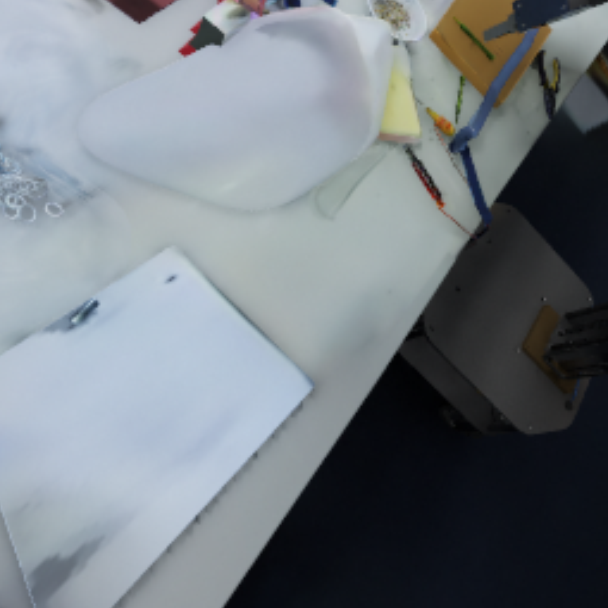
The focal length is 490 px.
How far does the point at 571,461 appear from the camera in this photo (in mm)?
1731

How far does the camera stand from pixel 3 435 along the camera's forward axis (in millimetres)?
457

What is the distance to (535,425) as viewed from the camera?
1.190 meters

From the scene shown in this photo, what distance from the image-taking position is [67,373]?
488mm

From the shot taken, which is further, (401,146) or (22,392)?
(401,146)

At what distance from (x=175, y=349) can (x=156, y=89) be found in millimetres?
303

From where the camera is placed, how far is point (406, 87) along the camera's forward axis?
0.747 meters

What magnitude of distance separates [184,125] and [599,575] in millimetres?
1982

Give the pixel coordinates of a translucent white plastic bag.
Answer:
(218, 139)

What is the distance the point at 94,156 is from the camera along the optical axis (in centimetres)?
55.9

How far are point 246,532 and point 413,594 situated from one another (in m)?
1.115

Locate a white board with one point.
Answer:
(191, 392)

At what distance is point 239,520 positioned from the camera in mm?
520

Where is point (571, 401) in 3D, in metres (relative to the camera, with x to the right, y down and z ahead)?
(0.718, 0.262, 1.253)

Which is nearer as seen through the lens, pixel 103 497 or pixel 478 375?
pixel 103 497

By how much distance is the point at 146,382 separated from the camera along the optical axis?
511 mm

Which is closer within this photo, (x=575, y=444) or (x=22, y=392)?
(x=22, y=392)

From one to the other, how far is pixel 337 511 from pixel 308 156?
107.3cm

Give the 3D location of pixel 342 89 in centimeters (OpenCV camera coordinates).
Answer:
(5.2, -27.7, 62.9)
